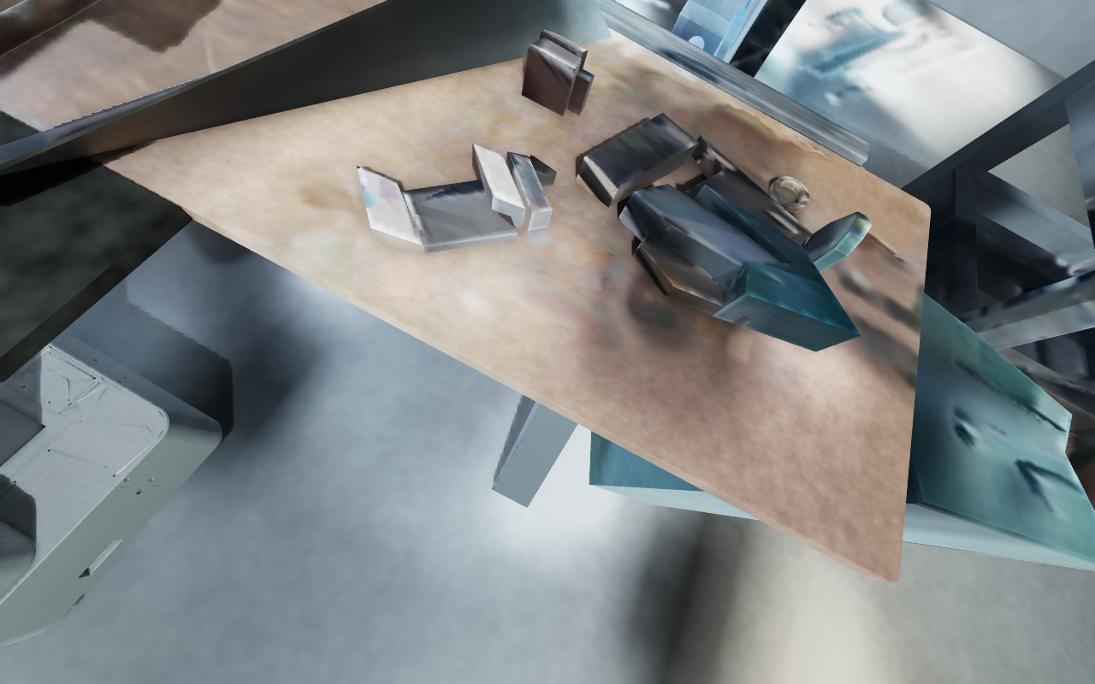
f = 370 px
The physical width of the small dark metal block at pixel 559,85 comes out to 58 mm.
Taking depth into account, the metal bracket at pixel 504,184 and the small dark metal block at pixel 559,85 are 121 mm apart.
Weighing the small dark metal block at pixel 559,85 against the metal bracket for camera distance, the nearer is the metal bracket.
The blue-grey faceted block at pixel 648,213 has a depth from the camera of 287 mm.
